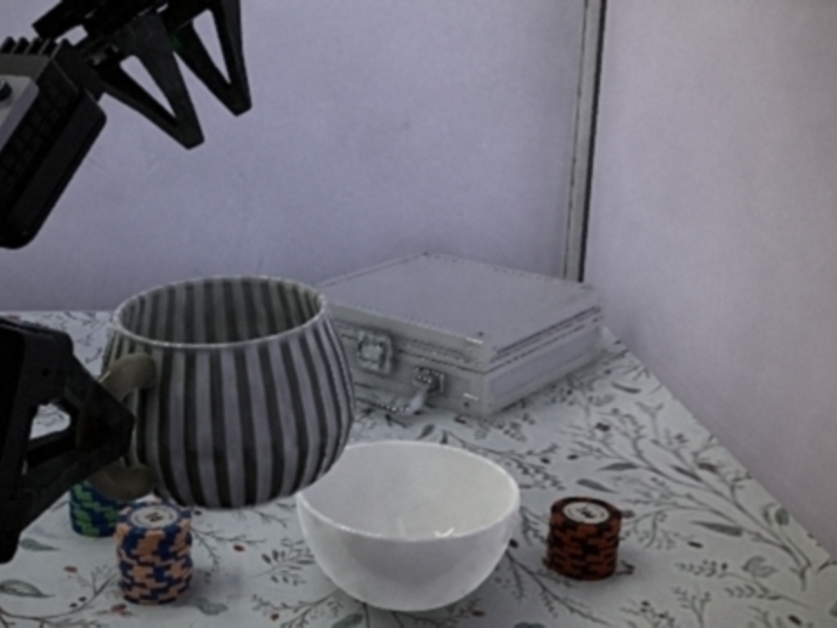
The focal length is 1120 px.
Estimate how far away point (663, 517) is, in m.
0.709
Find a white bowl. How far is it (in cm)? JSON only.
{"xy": [457, 518], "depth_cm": 65.5}
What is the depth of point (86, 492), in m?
0.664
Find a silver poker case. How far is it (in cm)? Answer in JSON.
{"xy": [447, 358], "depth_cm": 86.0}
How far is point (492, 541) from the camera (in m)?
0.572
